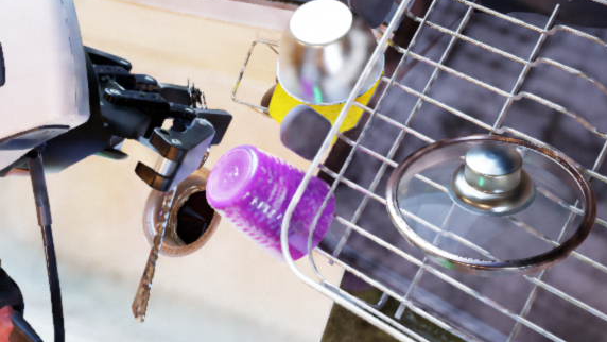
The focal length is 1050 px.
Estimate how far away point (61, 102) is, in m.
0.453
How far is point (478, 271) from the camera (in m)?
0.720
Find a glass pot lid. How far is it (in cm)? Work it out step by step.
Location: (503, 194)
Endpoints: (386, 205), (597, 205)
Apparent span = 597 - 386 = 211 px
True span ≈ 15.4 cm
Distance from the camera = focal length * true span / apparent span = 1050 * 15.4 / 211 = 76.6 cm
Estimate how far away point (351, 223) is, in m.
0.861
